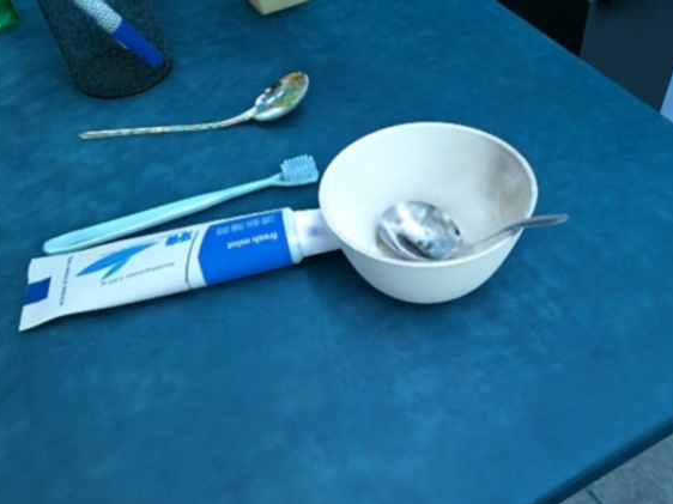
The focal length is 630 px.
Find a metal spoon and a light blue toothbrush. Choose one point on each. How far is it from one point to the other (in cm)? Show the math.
Metal spoon: at (412, 228), depth ≈ 39.3 cm
Light blue toothbrush: at (76, 241), depth ≈ 40.4 cm
Gap across the image ≈ 21.7 cm
Depth gap = 40.4 - 39.3 = 1.1 cm
Distance = √(gap across the image² + depth gap²) = √(21.7² + 1.1²) = 21.7 cm
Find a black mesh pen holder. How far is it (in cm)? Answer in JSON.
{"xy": [127, 80], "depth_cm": 51.2}
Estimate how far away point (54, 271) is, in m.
0.39
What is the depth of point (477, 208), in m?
0.39
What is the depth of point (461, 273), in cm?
31.8
